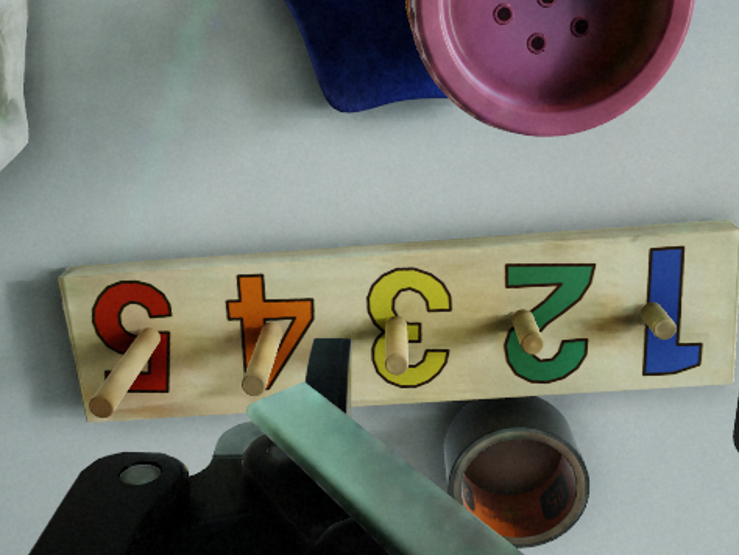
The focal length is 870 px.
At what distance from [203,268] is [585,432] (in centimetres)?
14.5

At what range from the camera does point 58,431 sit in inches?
12.34

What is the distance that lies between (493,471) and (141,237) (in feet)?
0.488

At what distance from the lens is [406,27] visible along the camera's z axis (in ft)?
0.820

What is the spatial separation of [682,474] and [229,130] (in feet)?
0.652

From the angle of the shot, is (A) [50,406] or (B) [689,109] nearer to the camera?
(B) [689,109]

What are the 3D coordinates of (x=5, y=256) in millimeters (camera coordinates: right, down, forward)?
(-123, -7, 292)

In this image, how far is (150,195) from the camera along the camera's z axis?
28.4 cm

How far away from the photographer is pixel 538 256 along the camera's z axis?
274mm

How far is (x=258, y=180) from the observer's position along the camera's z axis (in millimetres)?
281

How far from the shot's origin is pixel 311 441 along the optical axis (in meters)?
0.103

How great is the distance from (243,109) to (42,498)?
165mm

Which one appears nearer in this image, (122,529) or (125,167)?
(122,529)

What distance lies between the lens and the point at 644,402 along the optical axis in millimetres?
304

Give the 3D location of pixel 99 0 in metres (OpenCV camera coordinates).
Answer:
(-0.083, -0.085, 0.264)

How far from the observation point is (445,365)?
0.287 m

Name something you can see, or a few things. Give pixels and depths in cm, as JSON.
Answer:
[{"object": "tape roll", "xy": [463, 435], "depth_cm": 29.0}, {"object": "wooden number peg board", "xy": [633, 326], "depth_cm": 28.1}]

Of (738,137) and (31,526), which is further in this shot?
(31,526)
